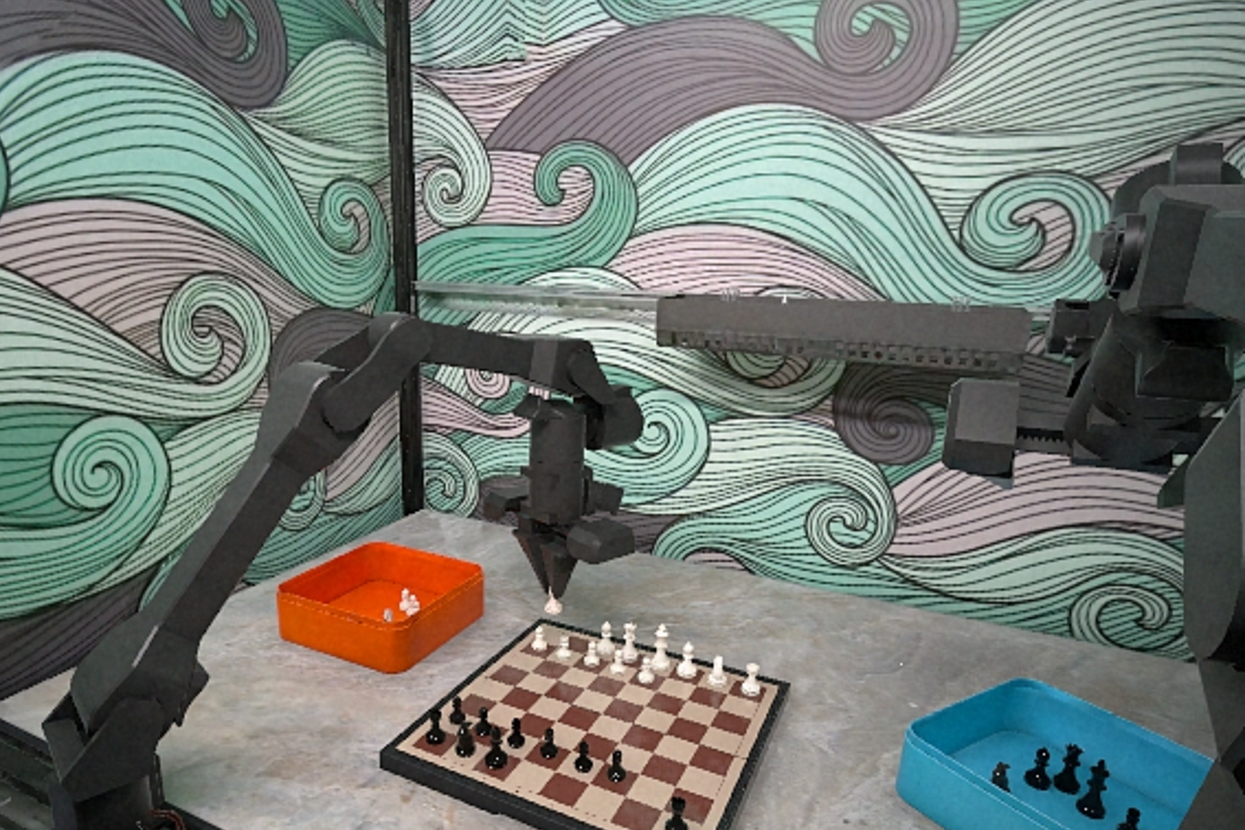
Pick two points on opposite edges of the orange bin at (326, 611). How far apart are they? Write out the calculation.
Real size ~ 22.1 cm
Opposite edges: (281, 583), (467, 627)
Apparent size = sqrt((467 - 281)**2 + (627 - 583)**2) = 191 px
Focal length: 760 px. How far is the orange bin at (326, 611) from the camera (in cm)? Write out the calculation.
Depth = focal length * real size / apparent size = 760 * 22.1 / 191 = 87.9 cm
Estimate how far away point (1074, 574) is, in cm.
93.0
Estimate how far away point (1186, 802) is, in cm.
60.5
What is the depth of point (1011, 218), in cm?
87.6
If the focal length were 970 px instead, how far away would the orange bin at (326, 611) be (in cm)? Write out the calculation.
Depth = focal length * real size / apparent size = 970 * 22.1 / 191 = 112.2 cm
